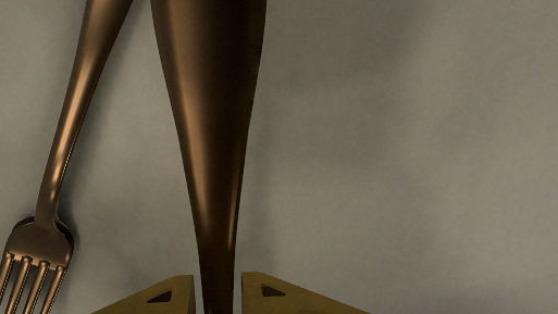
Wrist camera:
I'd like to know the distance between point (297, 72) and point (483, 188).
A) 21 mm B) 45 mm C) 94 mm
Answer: C
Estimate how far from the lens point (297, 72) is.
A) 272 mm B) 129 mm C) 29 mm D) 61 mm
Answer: B
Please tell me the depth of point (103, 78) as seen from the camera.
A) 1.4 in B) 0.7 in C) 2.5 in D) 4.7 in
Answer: D
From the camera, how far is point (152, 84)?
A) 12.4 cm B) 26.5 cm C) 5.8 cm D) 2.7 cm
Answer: A
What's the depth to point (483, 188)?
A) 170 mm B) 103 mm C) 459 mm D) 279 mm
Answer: A
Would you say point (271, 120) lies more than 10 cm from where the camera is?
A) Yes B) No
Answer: A
